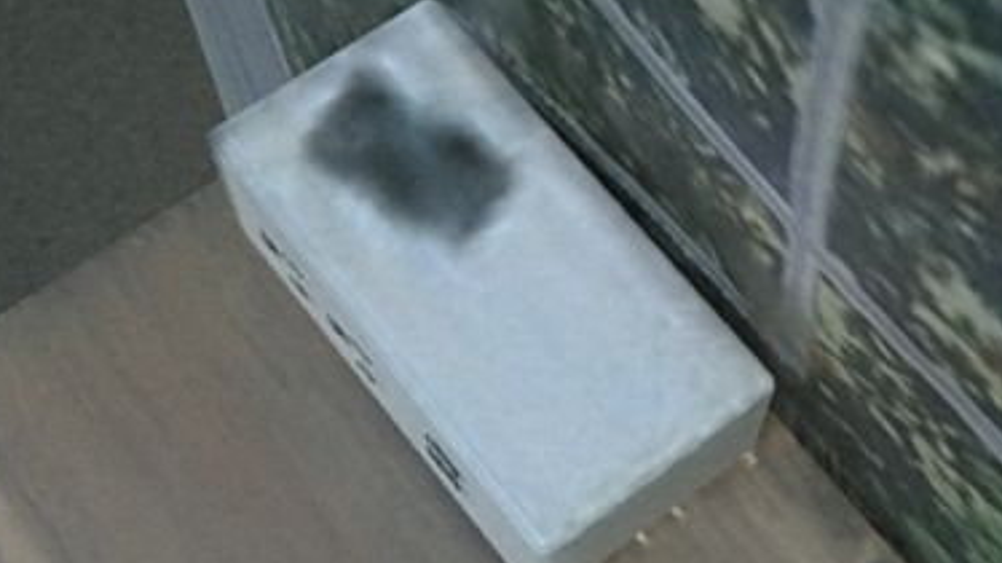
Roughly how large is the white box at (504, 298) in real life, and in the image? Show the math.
True size ≈ 14.4 cm
Edge pixels: (318, 64), (670, 508)
Size in the image = sqrt((670 - 318)^2 + (508 - 64)^2) = 567 px
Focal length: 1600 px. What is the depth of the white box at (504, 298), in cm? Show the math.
Depth = focal length * true size / size in the image = 1600 * 14.4 / 567 = 40.6 cm
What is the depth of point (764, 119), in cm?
32.0
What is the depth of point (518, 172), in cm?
40.0
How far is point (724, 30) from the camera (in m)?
0.310
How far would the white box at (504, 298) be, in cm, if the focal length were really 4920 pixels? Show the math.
Depth = focal length * true size / size in the image = 4920 * 14.4 / 567 = 125.0 cm
